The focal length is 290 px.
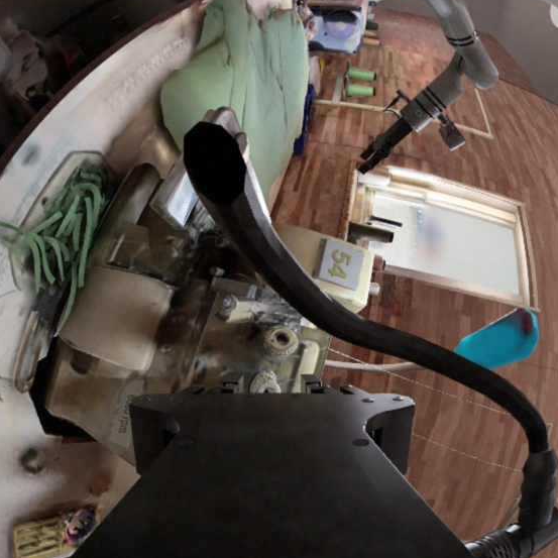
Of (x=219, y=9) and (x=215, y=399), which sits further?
(x=219, y=9)

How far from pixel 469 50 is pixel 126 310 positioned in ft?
1.925

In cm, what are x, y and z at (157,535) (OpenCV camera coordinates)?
(-1.4, 2.9, 2.1)

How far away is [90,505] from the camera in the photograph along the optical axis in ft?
0.732

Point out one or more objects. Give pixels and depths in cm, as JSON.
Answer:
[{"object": "blue gooseneck lamp", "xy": [514, 345], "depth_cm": 12.2}, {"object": "yellow compartment tray", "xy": [62, 521], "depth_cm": 16.9}]

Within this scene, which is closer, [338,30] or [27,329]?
[27,329]

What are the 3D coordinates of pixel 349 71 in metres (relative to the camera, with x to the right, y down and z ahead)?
(0.281, -0.810, 0.887)

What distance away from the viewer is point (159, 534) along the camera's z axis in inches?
0.84

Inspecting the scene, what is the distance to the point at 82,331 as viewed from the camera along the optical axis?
183mm

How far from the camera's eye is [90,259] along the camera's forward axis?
0.203 metres

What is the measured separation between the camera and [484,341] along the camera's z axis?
151mm

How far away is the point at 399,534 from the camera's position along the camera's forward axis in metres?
0.021

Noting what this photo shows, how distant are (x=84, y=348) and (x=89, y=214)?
10.6cm

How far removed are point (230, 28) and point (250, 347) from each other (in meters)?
0.406

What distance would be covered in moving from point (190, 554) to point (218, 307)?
0.195 m

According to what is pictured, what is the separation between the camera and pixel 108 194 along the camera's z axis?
222 millimetres

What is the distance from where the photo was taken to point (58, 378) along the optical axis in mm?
189

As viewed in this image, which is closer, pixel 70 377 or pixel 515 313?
pixel 515 313
